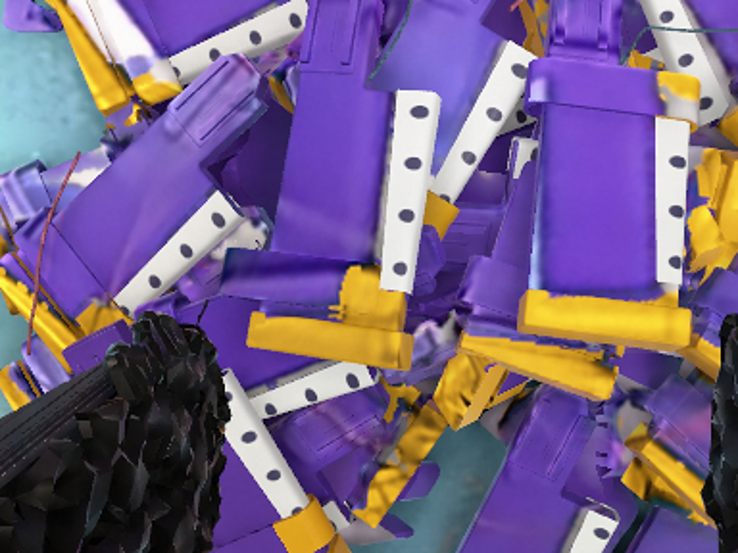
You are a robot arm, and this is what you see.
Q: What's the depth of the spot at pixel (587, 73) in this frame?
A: The spot at pixel (587, 73) has a depth from the camera of 18.4 cm.
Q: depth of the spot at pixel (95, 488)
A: The spot at pixel (95, 488) is at a depth of 5.2 cm.
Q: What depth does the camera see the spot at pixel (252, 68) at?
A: As far as I can tell, the spot at pixel (252, 68) is 20.5 cm from the camera.
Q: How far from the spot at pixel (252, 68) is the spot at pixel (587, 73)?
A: The distance from the spot at pixel (587, 73) to the spot at pixel (252, 68) is 8.1 cm.
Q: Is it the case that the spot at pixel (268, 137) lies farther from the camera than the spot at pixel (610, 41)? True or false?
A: True.
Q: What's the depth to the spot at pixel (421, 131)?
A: Measured from the camera, the spot at pixel (421, 131) is 17.8 cm away.
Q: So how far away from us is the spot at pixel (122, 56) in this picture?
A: The z-distance from the camera to the spot at pixel (122, 56) is 21.7 cm.
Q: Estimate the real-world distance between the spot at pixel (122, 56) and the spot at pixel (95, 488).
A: Between the spot at pixel (122, 56) and the spot at pixel (95, 488), the distance is 18.5 cm.
